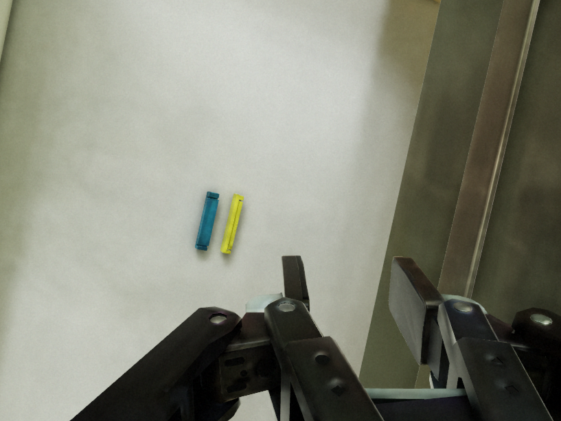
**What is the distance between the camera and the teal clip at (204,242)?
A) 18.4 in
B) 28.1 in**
A)

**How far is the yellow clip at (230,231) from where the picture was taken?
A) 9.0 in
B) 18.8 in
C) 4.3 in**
B)

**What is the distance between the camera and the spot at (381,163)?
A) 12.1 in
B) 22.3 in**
B)

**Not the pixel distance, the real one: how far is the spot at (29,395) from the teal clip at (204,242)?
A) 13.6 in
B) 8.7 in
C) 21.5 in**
B)

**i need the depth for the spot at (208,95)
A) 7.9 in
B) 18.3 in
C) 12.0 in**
B)

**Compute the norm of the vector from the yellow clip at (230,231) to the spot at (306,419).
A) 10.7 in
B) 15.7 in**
B)

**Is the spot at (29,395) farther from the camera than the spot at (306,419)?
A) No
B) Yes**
B)

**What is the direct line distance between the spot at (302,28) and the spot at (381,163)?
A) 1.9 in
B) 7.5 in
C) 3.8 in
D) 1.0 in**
B)

